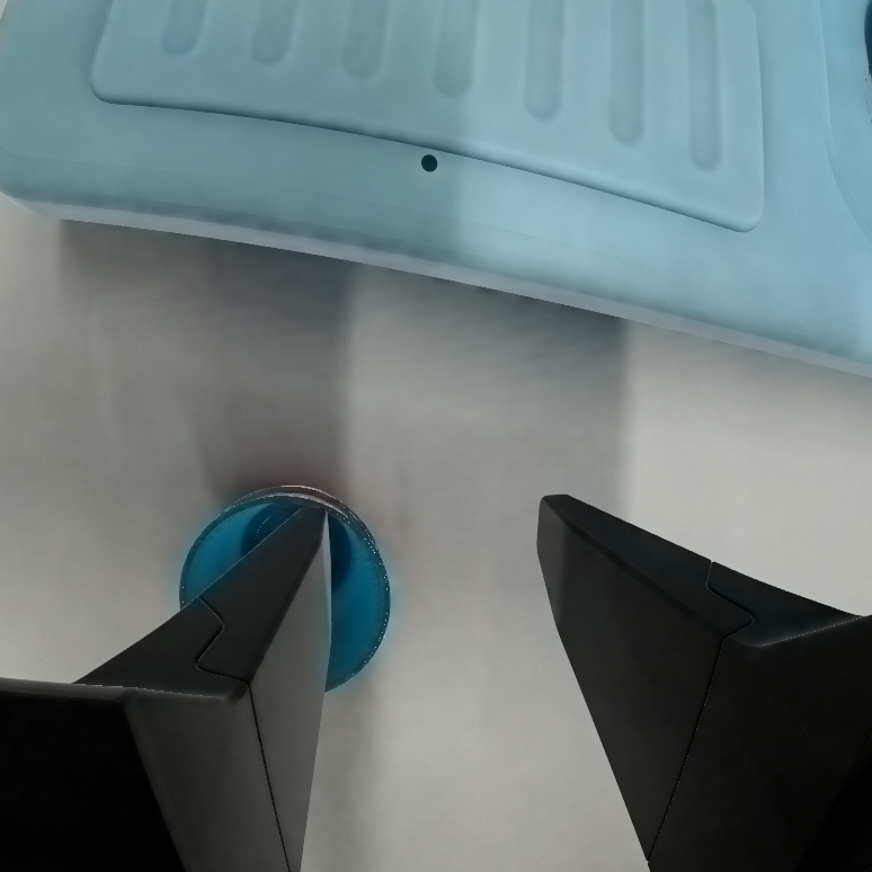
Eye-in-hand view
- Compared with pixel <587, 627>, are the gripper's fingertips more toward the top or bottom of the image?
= Top.
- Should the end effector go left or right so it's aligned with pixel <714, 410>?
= right
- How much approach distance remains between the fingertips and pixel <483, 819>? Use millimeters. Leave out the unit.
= 48
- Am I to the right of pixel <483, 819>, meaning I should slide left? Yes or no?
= No.
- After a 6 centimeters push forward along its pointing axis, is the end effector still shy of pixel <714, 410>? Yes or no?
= Yes.
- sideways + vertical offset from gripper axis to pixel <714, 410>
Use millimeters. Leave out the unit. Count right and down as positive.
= [105, 18]
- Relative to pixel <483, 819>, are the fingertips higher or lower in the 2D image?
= Higher.
